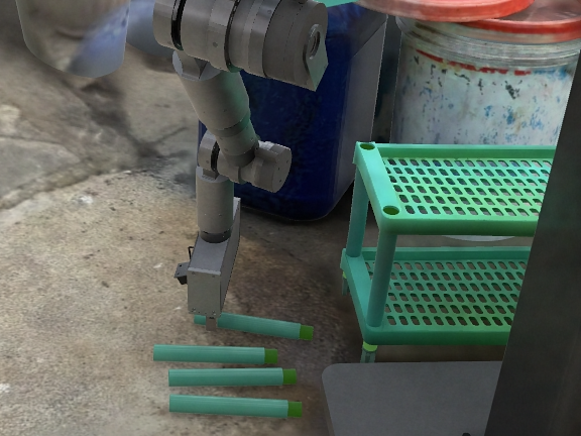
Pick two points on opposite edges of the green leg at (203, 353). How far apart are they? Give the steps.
Real size ~ 16.9 cm
Opposite edges: (153, 352), (277, 356)
Apparent size = sqrt((277 - 153)**2 + (356 - 352)**2) = 124 px
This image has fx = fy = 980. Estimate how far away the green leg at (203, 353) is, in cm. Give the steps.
Depth = focal length * real size / apparent size = 980 * 16.9 / 124 = 133.6 cm
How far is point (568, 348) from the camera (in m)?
0.90
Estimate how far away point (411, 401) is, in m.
1.24
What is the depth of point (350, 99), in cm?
156.7
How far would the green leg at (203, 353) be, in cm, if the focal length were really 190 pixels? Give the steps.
Depth = focal length * real size / apparent size = 190 * 16.9 / 124 = 25.9 cm
